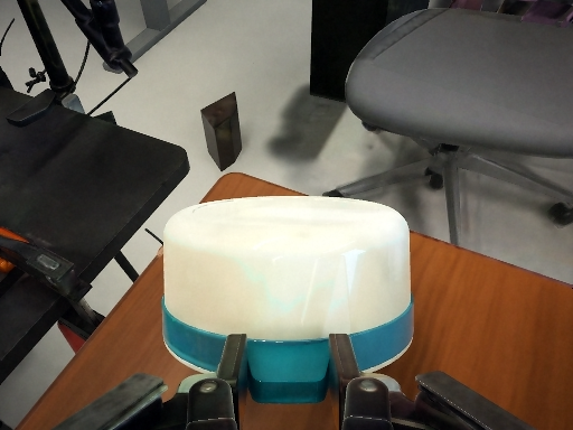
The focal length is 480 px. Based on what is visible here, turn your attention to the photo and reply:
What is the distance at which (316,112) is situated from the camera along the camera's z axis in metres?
1.679

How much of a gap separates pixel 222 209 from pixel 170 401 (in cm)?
11.5

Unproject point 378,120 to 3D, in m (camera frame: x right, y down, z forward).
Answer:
(0.172, -0.176, 0.893)

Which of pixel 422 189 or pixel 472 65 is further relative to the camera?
pixel 422 189

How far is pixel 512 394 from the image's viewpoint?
269 mm

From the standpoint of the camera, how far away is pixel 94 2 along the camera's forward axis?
1.551ft

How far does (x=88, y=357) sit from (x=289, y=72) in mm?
1689

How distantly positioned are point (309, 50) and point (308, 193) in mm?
799

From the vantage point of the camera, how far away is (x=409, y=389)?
27.2 centimetres

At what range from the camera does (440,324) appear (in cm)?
29.8

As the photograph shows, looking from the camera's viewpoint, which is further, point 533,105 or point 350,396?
point 533,105

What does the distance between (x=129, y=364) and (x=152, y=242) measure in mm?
1053

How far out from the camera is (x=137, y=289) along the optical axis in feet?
1.044

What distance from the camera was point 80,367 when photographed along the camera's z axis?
28.3cm

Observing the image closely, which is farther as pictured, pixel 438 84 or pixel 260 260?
pixel 438 84

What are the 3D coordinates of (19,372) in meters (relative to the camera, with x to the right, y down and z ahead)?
(-0.590, 0.348, 1.062)

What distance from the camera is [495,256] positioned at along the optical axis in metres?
1.258
